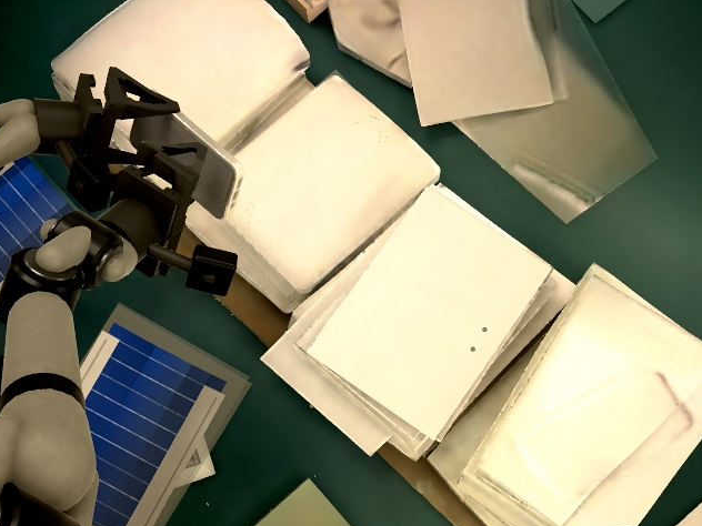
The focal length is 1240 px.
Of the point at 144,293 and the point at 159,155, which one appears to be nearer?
the point at 159,155

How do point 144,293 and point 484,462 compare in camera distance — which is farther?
point 144,293

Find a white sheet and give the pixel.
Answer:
(411, 320)

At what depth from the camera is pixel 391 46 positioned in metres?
1.593

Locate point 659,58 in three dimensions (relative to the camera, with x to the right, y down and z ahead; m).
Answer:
(0.402, -0.267, 1.612)

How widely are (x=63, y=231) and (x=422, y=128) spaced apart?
63.5 cm

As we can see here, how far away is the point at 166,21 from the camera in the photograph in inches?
58.80

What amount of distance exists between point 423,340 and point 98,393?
1.202ft

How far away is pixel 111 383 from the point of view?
137.2 cm

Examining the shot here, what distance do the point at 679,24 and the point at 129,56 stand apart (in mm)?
714

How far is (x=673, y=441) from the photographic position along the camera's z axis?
1329mm

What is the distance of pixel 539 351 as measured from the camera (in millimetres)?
1402

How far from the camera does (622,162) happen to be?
157.3 centimetres

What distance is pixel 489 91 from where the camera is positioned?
158.0cm

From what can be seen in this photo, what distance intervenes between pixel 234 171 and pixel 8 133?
0.227 meters

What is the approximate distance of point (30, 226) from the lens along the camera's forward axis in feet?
5.102

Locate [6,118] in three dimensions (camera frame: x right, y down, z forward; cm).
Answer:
(-34.8, -14.6, 124.6)

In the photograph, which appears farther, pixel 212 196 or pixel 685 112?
pixel 685 112

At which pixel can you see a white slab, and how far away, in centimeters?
[291, 147], 150.7 centimeters
